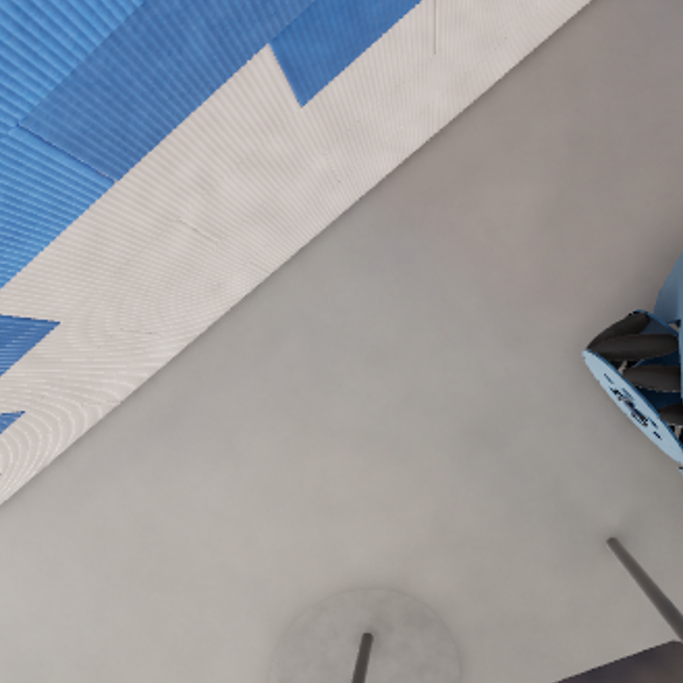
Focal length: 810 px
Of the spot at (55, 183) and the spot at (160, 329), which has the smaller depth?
The nearer one is the spot at (55, 183).
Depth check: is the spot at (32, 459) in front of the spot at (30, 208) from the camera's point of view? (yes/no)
No
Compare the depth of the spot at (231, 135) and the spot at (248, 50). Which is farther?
Looks like the spot at (231, 135).
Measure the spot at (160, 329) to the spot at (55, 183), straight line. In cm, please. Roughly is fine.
51 cm
